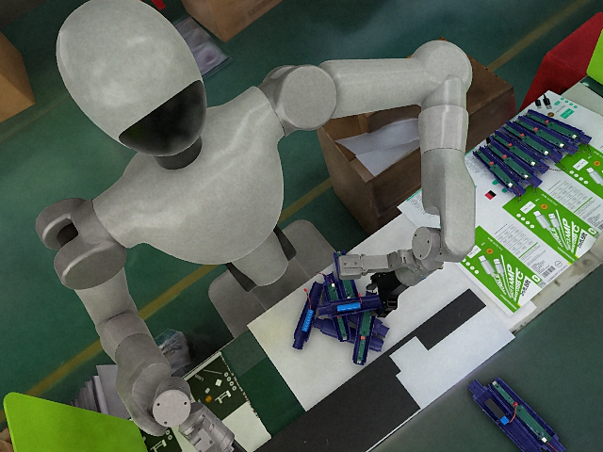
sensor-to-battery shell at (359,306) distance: 108 cm
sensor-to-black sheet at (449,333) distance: 105 cm
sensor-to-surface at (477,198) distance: 119 cm
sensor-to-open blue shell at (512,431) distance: 94 cm
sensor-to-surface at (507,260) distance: 110 cm
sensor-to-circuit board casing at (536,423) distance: 93 cm
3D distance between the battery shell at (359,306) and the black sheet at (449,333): 20 cm
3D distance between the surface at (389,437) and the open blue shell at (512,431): 24 cm
